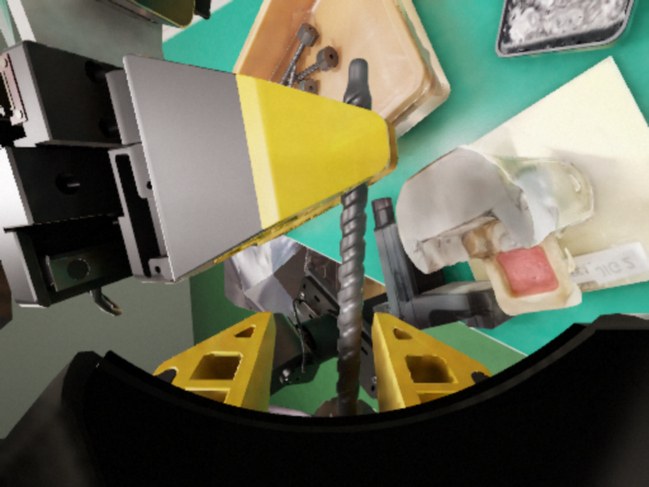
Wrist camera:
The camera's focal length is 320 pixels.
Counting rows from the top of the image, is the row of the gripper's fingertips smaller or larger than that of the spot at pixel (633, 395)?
Smaller
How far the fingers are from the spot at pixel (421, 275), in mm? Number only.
228
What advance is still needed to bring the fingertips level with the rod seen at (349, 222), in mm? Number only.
14
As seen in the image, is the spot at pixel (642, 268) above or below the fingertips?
Above
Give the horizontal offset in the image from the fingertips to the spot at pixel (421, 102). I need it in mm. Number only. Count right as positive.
82
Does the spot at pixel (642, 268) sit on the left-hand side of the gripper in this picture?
No
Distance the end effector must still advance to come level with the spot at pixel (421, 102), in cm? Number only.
21.5
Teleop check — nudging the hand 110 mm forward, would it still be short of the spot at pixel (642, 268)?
No
